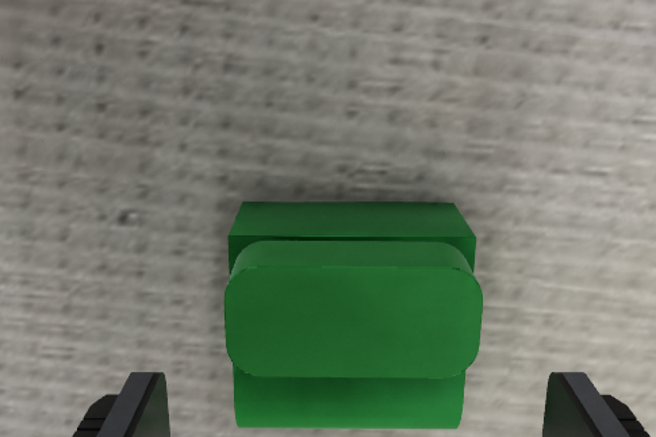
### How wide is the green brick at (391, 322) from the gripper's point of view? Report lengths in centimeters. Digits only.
6.0

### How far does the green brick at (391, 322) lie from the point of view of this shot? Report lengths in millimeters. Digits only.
182

